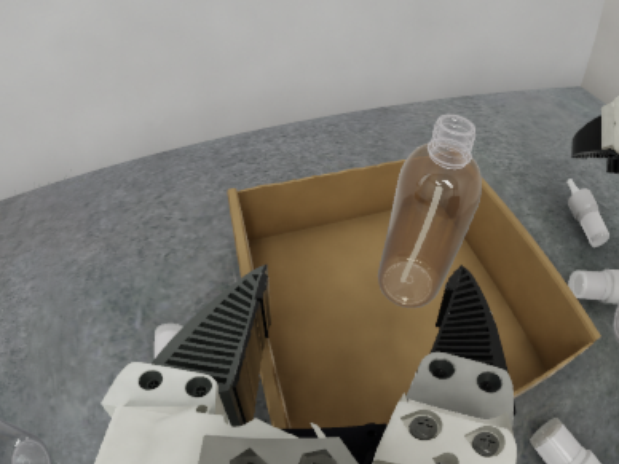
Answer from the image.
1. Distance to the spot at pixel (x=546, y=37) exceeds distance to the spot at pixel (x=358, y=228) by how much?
0.108 meters
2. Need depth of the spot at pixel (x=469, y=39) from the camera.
0.318 meters
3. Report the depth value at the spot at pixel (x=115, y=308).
0.195 meters
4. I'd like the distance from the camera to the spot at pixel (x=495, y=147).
0.302 meters
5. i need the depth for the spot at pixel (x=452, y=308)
0.087 meters
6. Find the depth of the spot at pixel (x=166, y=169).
0.286 meters
